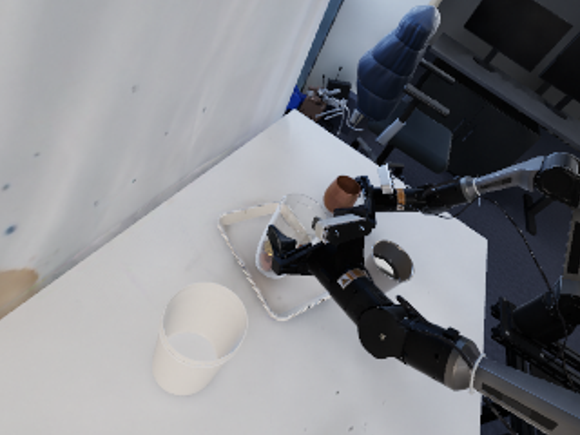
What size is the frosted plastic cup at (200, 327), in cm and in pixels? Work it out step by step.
Actual size ≈ 15.5 cm
Edge pixels: (154, 378), (233, 292)
Size in the image = √((233 − 154)² + (378 − 292)²) = 117 px
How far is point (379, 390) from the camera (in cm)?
60.0
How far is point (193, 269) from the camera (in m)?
0.603
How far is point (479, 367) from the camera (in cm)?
35.7
